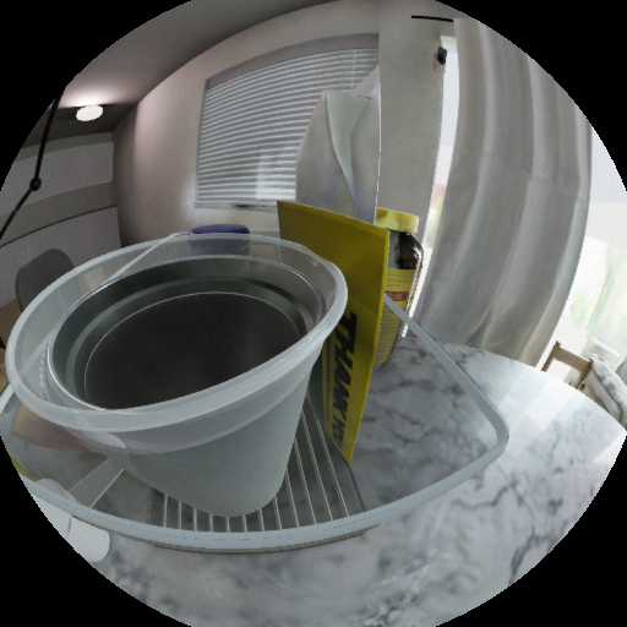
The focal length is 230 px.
Could you estimate how far the spot at [376, 563] is from the camera? (in mm) Leave out the unit. -> 77
Judge whether the white angular packaging at pixel [341, 161] lies more than 110 mm away from the camera. -> no
Can you tell how far the large canister at pixel [244, 429] is from the camera? (in mm) Leave out the unit. -> 42
Distance of the white angular packaging at pixel [341, 161] relative to the large canister at pixel [244, 429]? (in mm) Leave out the unit. -> 98
